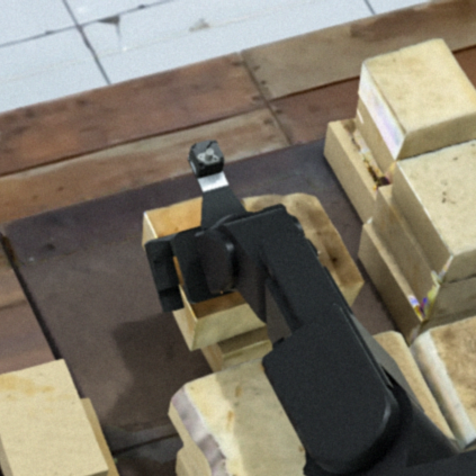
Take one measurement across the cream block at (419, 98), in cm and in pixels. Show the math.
Real size ≈ 10.6 cm
Opposite edges: (370, 114), (471, 82)
Apparent size = √((471 - 370)² + (114 - 82)²) = 106 px
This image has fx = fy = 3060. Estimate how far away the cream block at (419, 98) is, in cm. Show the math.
Distance = focal length × real size / apparent size = 3060 × 10.6 / 106 = 306.0 cm
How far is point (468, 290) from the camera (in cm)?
295.8
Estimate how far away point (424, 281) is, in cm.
295.9
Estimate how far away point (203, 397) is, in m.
2.70
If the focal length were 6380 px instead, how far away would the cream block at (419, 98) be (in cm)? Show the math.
Distance = focal length × real size / apparent size = 6380 × 10.6 / 106 = 638.0 cm
